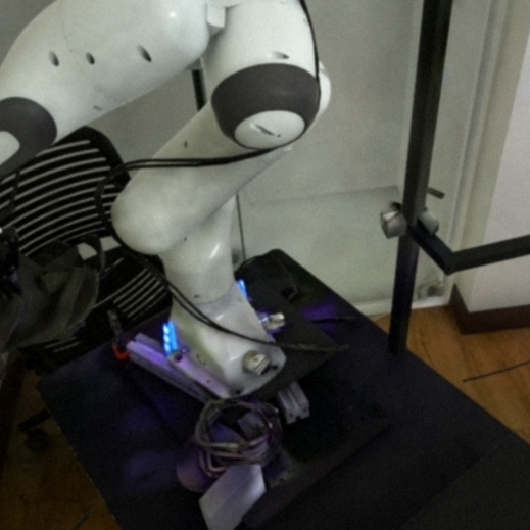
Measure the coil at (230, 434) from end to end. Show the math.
Actual size ≈ 13.7 cm
Edges: (196, 442), (280, 423)
Size in the image = sqrt((280 - 196)^2 + (442 - 423)^2) = 86 px
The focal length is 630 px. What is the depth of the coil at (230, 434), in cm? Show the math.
Depth = focal length * actual size / size in the image = 630 * 13.7 / 86 = 100.4 cm
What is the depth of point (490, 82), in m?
1.689
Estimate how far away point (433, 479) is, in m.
0.986
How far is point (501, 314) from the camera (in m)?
2.105
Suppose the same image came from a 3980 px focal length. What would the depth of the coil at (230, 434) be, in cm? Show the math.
Depth = focal length * actual size / size in the image = 3980 * 13.7 / 86 = 634.0 cm
